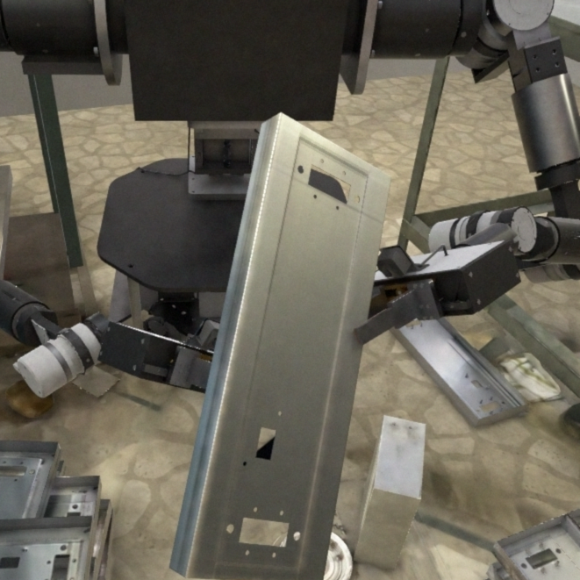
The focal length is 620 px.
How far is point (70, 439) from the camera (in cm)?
124.8
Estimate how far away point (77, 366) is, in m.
0.760
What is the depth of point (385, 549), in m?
1.020
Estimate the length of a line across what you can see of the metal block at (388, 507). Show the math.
Actual span ≈ 25.5 cm
Edges: (373, 565), (411, 421)
Apparent span = √((411 - 373)² + (565 - 421)²) = 149 px
